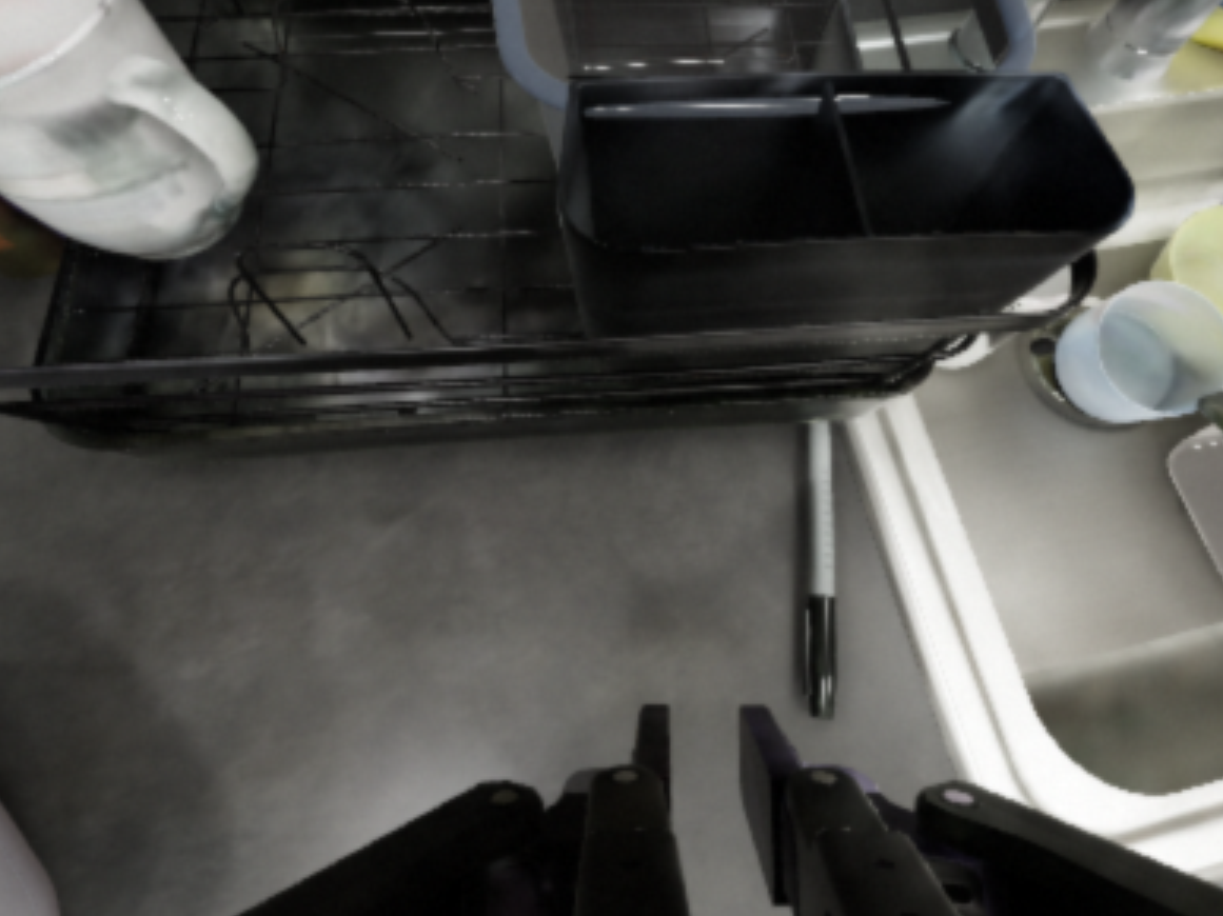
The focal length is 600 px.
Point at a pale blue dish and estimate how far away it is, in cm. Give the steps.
Pixel: (1161, 333)
Edge pixels: (1135, 284), (1153, 416)
Size in the image = √((1153 - 1135)² + (416 - 284)²) = 133 px
Real size ≈ 10.1 cm
Distance = focal length · real size / size in the image = 600 · 10.1 / 133 = 45.6 cm
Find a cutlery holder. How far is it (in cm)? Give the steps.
Pixel: (839, 187)
Edge pixels: (556, 210), (1130, 181)
Size in the image = √((1130 - 556)² + (210 - 181)²) = 575 px
Real size ≈ 15.5 cm
Distance = focal length · real size / size in the image = 600 · 15.5 / 575 = 16.2 cm
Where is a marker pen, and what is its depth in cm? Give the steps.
Pixel: (823, 554)
Edge pixels: (820, 423), (820, 593)
Size in the image = 593 - 423 = 170 px
Real size ≈ 7.9 cm
Distance = focal length · real size / size in the image = 600 · 7.9 / 170 = 27.9 cm
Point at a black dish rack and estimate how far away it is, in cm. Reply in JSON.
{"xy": [396, 358], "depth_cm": 16.8}
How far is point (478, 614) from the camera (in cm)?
26.4
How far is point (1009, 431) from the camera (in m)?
0.449
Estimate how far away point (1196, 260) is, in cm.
50.2
